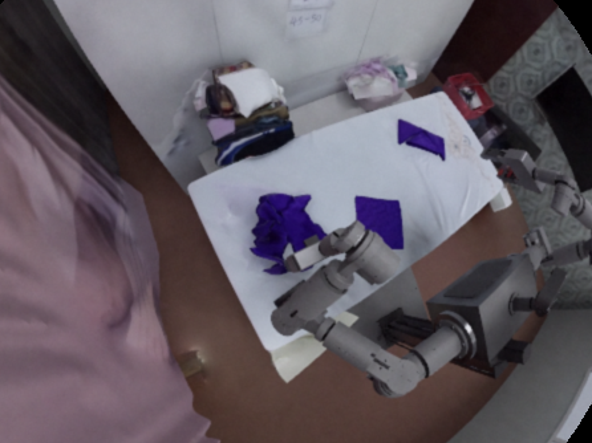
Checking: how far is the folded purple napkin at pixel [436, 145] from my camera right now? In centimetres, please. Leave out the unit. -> 123
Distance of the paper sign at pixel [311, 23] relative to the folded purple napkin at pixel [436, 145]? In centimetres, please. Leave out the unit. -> 96
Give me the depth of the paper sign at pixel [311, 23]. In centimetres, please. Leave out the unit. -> 100
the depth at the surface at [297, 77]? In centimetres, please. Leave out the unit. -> 136
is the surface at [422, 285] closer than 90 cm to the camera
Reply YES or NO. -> NO
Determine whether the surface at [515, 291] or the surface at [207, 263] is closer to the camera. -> surface at [515, 291]
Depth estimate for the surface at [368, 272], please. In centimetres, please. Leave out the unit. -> 40
